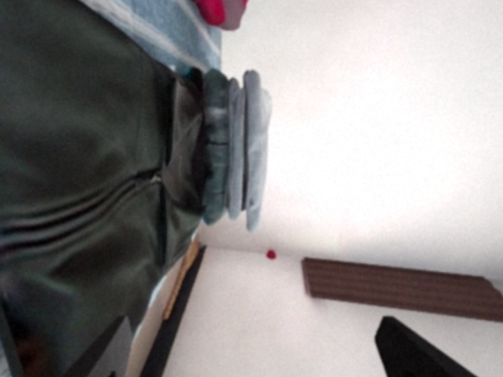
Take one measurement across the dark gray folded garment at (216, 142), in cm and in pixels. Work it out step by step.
Actual span ≈ 26.1 cm
Endpoints: (215, 222), (217, 68)
Span in pixels = √((217 - 215)² + (222 - 68)²) = 154 px
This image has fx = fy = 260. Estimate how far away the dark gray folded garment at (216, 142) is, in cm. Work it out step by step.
Depth = focal length × actual span / span in pixels = 260 × 26.1 / 154 = 44.1 cm
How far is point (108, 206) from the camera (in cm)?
18.5
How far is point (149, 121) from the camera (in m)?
0.258
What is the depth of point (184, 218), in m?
0.365
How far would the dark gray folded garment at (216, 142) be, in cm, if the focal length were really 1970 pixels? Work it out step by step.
Depth = focal length × actual span / span in pixels = 1970 × 26.1 / 154 = 333.9 cm
